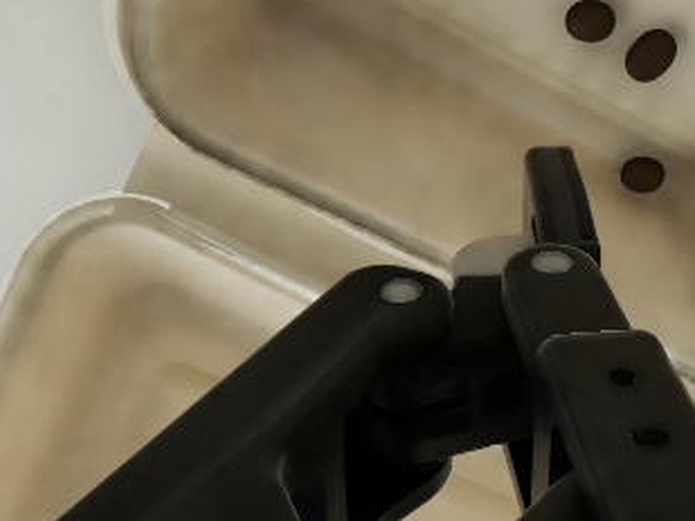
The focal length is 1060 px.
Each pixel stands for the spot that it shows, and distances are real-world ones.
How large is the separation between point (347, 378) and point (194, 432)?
1.6 centimetres

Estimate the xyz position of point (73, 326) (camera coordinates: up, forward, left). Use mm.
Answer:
(-13, 217, 54)

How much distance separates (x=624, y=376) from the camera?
9.6 centimetres

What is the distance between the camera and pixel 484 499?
0.812ft

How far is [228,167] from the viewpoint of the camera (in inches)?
8.00

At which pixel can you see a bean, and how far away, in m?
(662,46), 0.217 m

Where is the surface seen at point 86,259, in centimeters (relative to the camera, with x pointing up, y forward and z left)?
(0.0, 21.0, 5.0)

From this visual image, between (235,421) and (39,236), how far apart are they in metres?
0.109

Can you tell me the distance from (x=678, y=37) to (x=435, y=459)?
0.436 feet

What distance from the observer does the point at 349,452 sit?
13.0 cm

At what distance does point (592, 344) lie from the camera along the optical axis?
0.101 meters

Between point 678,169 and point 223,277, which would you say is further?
point 678,169

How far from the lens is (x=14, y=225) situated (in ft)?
0.851

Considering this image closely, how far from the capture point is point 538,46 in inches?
8.78

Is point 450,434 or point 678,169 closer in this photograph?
point 450,434

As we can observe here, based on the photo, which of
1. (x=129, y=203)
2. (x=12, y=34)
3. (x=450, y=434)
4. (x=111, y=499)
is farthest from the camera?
(x=12, y=34)

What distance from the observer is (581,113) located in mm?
234
